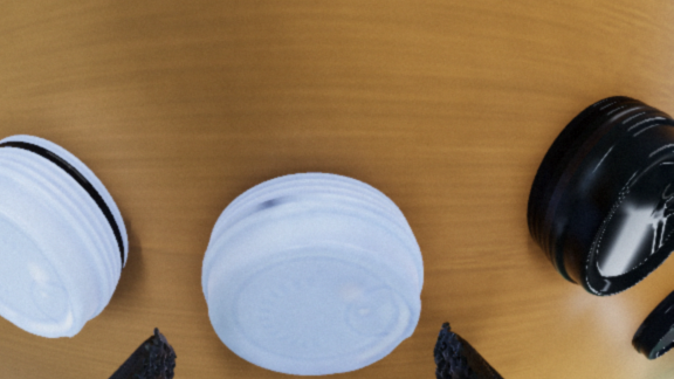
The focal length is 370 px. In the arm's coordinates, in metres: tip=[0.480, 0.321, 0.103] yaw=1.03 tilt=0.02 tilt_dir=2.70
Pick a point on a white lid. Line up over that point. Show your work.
White lid: pixel (14, 151)
Going straight down, the gripper lands at: (304, 322)
Error right in the image ≈ -0.106 m
Error up in the image ≈ 0.059 m
Image right, in the arm's axes = (cos(yaw), sin(yaw)) = (cos(1.03), sin(1.03)) = (0.515, 0.857)
Image up, in the arm's axes = (-sin(yaw), cos(yaw)) = (-0.857, 0.515)
Move = error right × image right + error up × image up = -0.106 × (0.515, 0.857) + 0.059 × (-0.857, 0.515) = (-0.105, -0.060) m
Goal = tip + move = (0.480, 0.321) + (-0.105, -0.060) = (0.375, 0.261) m
Length of the move = √((-0.105)² + (-0.060)²) = 0.121 m
Lined up before moving (within 0.02 m)? 0.121 ≥ 0.02, so no
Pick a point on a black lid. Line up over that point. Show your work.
Black lid: pixel (604, 129)
Going straight down, the gripper lands at: (304, 322)
Error right in the image ≈ 0.104 m
Error up in the image ≈ 0.071 m
Image right, in the arm's axes = (cos(yaw), sin(yaw)) = (cos(1.03), sin(1.03)) = (0.515, 0.857)
Image up, in the arm's axes = (-sin(yaw), cos(yaw)) = (-0.857, 0.515)
Move = error right × image right + error up × image up = 0.104 × (0.515, 0.857) + 0.071 × (-0.857, 0.515) = (-0.007, 0.126) m
Goal = tip + move = (0.480, 0.321) + (-0.007, 0.126) = (0.473, 0.447) m
Length of the move = √((-0.007)² + 0.126²) = 0.126 m
Lined up before moving (within 0.02 m)? 0.126 ≥ 0.02, so no
